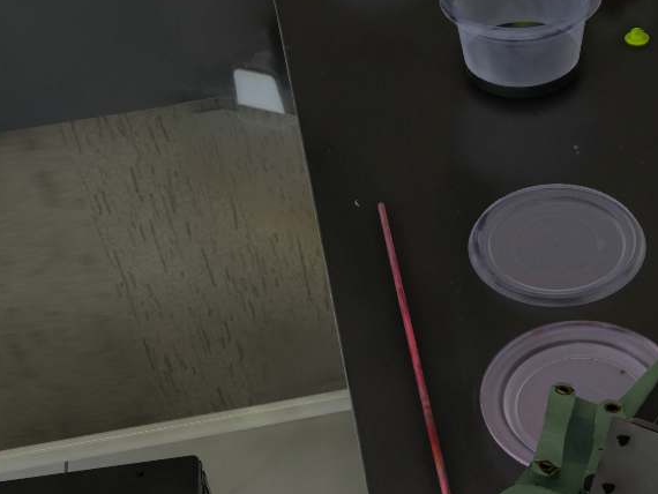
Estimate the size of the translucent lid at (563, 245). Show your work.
True size ≈ 10.0 cm
Endpoints: (468, 245), (646, 245)
Apparent size = 646 - 468 = 178 px
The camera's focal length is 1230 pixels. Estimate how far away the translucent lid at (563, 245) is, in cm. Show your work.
Distance = focal length * true size / apparent size = 1230 * 10.0 / 178 = 69.1 cm
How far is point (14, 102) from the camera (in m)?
1.35
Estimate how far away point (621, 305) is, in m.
0.67
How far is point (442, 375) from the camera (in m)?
0.64
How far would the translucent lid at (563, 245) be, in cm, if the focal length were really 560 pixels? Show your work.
Distance = focal length * true size / apparent size = 560 * 10.0 / 178 = 31.5 cm
